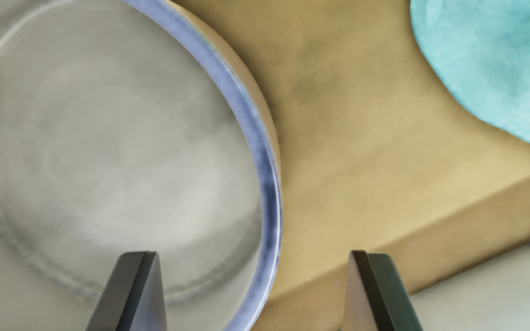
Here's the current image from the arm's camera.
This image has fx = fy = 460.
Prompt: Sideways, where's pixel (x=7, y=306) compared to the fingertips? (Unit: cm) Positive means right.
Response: -6.7

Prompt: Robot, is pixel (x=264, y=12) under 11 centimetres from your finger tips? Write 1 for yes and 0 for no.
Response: 1

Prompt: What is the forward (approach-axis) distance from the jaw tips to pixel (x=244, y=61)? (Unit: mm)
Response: 40

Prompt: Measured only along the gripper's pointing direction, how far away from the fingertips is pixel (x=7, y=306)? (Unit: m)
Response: 0.027

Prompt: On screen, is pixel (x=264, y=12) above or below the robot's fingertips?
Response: above

